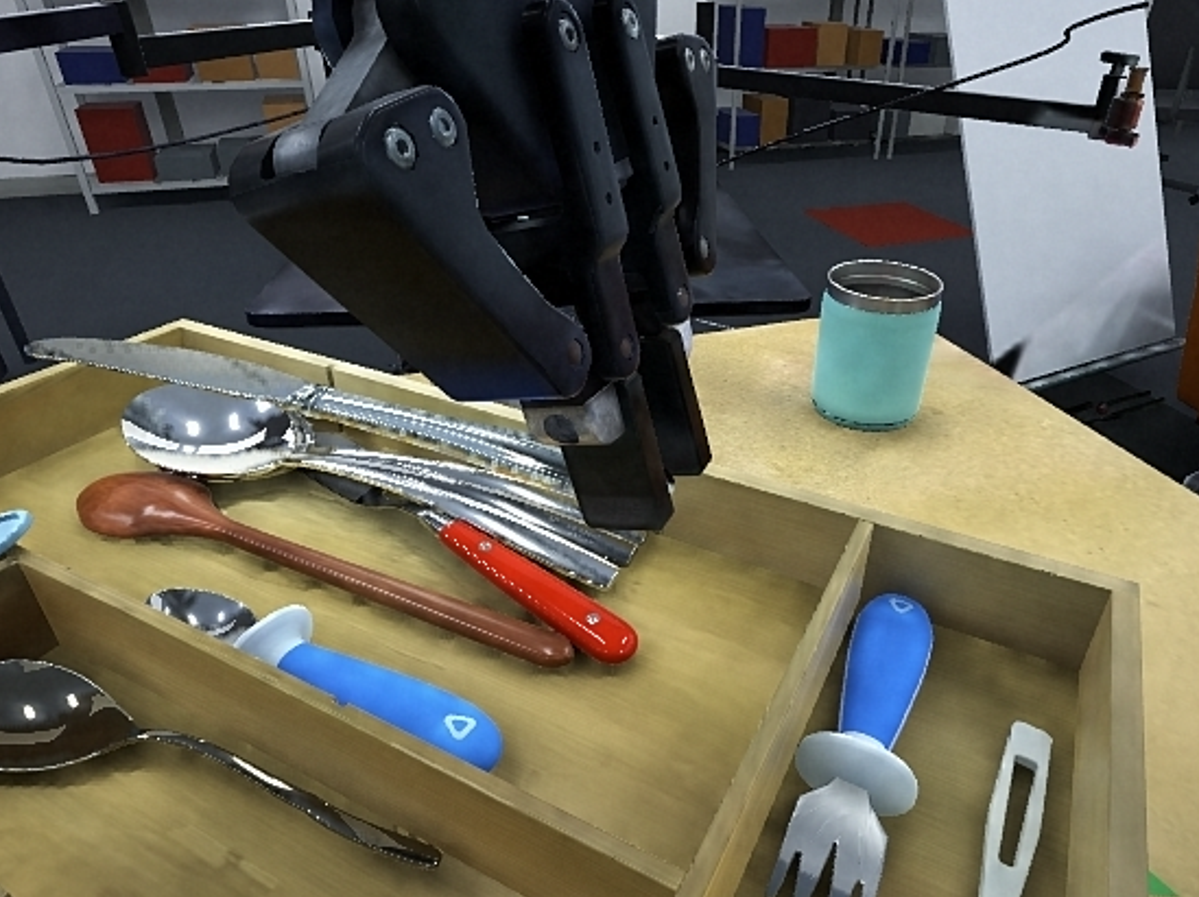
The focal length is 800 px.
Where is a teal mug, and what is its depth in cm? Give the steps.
Location: (863, 383)
Edge pixels: (856, 429), (890, 262)
Apparent size = √((890 - 856)² + (429 - 262)²) = 170 px
Actual size ≈ 14.1 cm
Distance = focal length × actual size / apparent size = 800 × 14.1 / 170 = 66.4 cm
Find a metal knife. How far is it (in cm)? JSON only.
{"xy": [212, 372], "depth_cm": 24.7}
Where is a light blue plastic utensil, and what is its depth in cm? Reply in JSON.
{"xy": [12, 527], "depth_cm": 25.0}
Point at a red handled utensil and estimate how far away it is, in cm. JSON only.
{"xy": [568, 618], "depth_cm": 26.3}
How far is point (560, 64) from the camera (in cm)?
13.5
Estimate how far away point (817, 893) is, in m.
0.198
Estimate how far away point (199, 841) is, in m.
0.204
